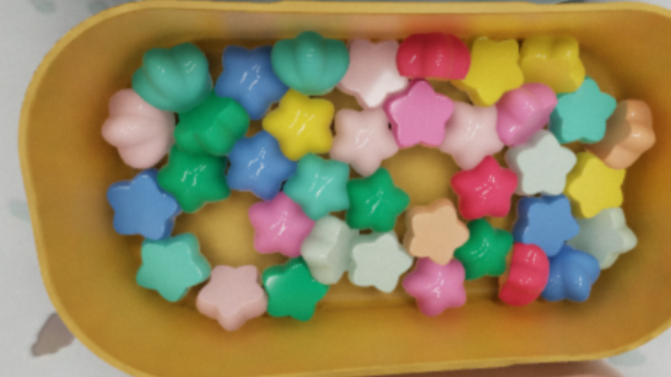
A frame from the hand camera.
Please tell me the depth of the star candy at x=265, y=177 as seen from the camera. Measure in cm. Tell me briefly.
The distance from the camera to the star candy at x=265, y=177 is 14.5 cm.
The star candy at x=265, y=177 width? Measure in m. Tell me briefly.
To grasp the star candy at x=265, y=177, the gripper must open about 0.019 m.
